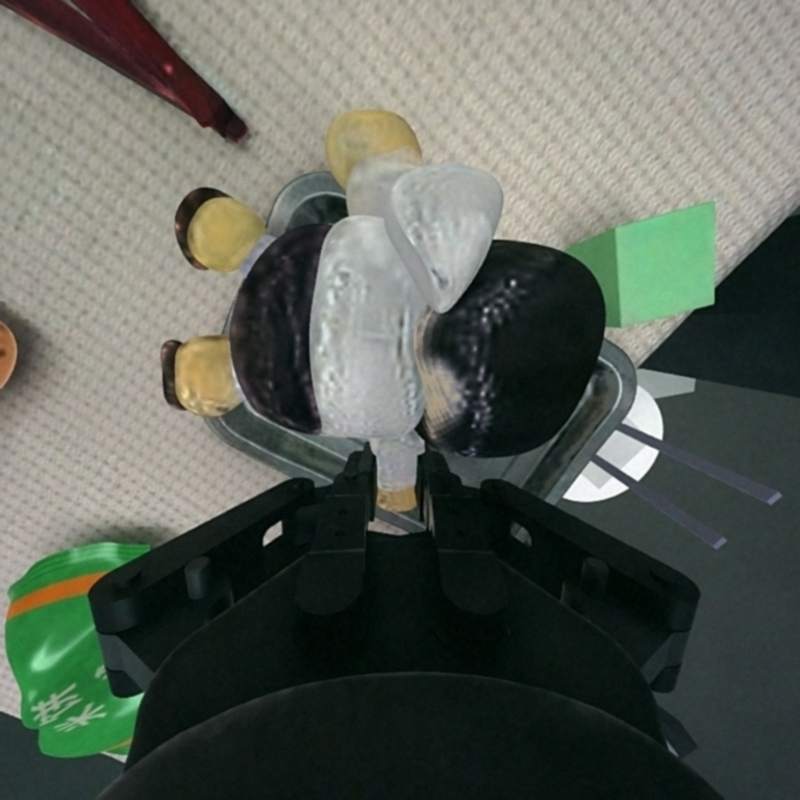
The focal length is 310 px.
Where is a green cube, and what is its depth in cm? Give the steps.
Position in the image: (642, 258)
Edge pixels: (637, 220), (663, 317)
Span in pixels = √((663 − 637)² + (317 − 220)²) = 100 px
Real span ≈ 5.1 cm
Depth = focal length × real span ÷ span in pixels = 310 × 5.1 ÷ 100 = 15.8 cm
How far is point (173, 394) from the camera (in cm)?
13.2
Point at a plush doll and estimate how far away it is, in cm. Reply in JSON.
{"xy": [421, 258], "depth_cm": 8.3}
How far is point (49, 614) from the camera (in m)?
0.200
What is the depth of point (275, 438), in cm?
21.9
